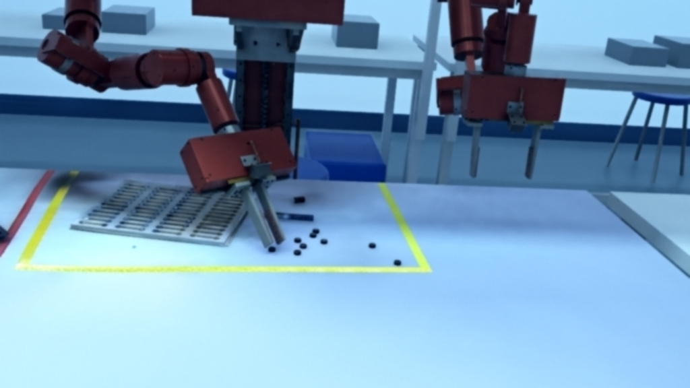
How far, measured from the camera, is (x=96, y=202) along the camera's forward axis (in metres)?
1.179

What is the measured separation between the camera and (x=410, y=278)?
1010 mm

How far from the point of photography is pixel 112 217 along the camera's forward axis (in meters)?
1.110

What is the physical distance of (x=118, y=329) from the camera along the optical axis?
830 mm

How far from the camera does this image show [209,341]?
823mm

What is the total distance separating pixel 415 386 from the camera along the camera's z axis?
0.771m

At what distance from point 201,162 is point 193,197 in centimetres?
20.8

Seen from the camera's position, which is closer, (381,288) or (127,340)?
(127,340)

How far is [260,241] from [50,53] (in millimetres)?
492

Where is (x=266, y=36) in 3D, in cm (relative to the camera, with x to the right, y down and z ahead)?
(-18.3, -36.8, 164.0)

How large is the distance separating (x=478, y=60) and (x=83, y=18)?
184.0 cm

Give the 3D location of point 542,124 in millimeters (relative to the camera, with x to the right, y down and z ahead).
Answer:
(335, -119, 1198)

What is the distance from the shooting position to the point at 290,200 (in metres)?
1.256

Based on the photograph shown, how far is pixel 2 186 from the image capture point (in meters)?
1.213

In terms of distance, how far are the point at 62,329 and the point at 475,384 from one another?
0.479 m

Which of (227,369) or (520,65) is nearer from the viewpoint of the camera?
(227,369)

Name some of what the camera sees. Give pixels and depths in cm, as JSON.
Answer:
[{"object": "slotted board", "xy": [125, 213], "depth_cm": 112.9}]
